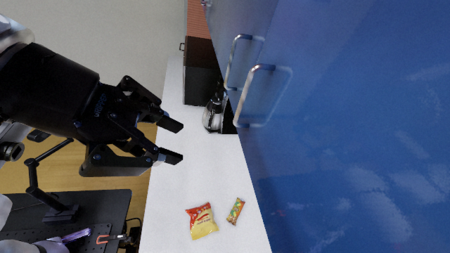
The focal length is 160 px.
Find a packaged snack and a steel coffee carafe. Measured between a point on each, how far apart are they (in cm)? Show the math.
Packaged snack: pixel (235, 209), depth ≈ 74.6 cm
Steel coffee carafe: pixel (211, 117), depth ≈ 93.8 cm
Gap in the image plane ≈ 45.6 cm
Depth gap = 93.8 - 74.6 = 19.2 cm
Straight-line distance = √(gap in the image plane² + depth gap²) = √(45.6² + 19.2²) = 49.5 cm
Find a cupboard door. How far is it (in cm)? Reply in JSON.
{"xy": [212, 4], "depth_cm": 63.8}
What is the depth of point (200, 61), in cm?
102.3
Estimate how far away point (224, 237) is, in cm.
68.3
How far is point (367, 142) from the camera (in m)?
0.097
